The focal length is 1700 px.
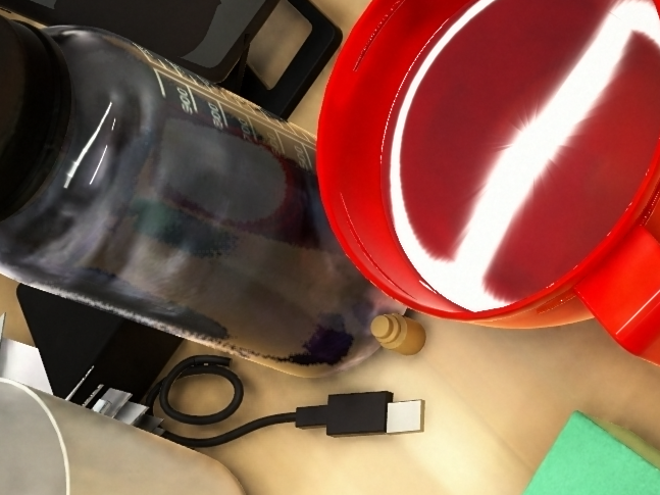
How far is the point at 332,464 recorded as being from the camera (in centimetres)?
66.2

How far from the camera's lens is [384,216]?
0.616 metres

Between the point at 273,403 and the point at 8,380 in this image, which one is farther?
the point at 273,403

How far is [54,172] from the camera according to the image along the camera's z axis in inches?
20.86

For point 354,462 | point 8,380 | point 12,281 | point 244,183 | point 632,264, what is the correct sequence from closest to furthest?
point 632,264 < point 244,183 < point 8,380 < point 354,462 < point 12,281

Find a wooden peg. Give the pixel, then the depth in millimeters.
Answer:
(405, 343), 642 millimeters

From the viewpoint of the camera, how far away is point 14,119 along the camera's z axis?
50.9 centimetres

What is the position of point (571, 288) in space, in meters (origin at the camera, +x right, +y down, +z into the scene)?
(0.076, 0.013, 0.535)

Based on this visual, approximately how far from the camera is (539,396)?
2.019ft

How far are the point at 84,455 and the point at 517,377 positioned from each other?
0.523 feet

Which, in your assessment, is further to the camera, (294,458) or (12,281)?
(12,281)

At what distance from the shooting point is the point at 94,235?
0.538m

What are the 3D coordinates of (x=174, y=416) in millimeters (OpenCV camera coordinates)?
(-64, 70, 707)

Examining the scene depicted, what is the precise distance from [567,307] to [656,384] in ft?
0.199

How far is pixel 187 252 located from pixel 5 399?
0.390 feet

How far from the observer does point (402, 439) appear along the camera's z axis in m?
0.646

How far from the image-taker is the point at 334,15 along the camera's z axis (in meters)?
0.723

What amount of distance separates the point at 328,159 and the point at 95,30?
0.318 ft
